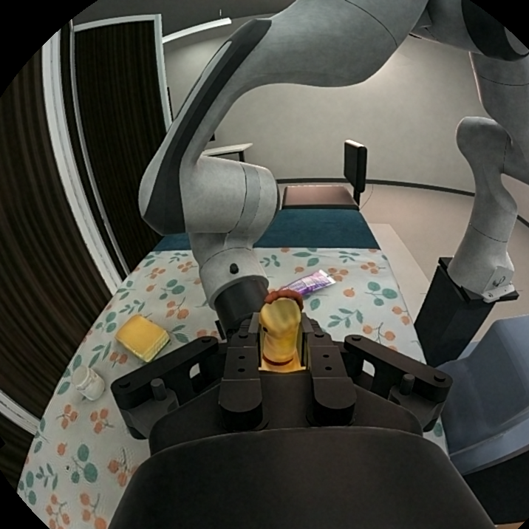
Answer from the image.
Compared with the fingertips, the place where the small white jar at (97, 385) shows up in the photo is lower.
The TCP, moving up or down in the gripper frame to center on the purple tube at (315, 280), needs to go 31 mm down.
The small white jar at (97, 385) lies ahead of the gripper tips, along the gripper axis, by 116 mm.
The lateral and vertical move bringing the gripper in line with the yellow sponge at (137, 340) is 258 mm left and 116 mm down.
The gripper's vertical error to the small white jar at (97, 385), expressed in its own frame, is 173 mm down.
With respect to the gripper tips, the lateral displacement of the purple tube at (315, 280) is 82 mm right.
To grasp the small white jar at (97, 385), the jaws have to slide left.
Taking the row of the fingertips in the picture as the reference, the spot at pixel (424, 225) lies above it.
